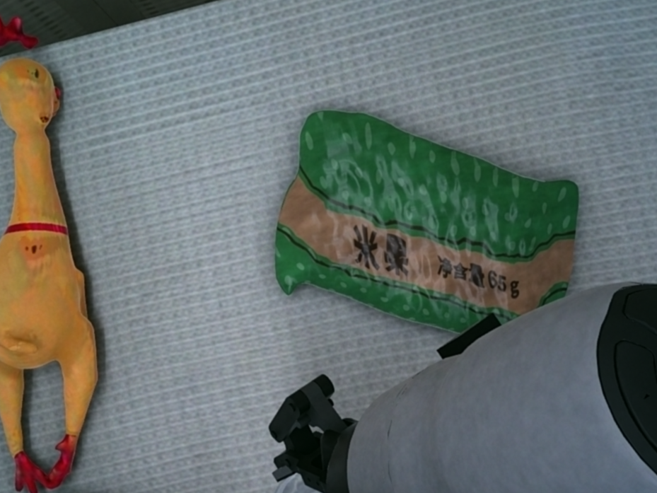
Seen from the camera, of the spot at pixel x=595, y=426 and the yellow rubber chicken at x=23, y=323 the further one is the yellow rubber chicken at x=23, y=323.
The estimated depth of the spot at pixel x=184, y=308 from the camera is 65 cm.
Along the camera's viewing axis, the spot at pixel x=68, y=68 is 67 cm out.
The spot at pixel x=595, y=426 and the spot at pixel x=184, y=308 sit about 45 cm from each other.
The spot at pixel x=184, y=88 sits 66 cm from the camera.
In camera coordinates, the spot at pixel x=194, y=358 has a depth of 64 cm.
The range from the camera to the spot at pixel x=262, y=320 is 64 cm.
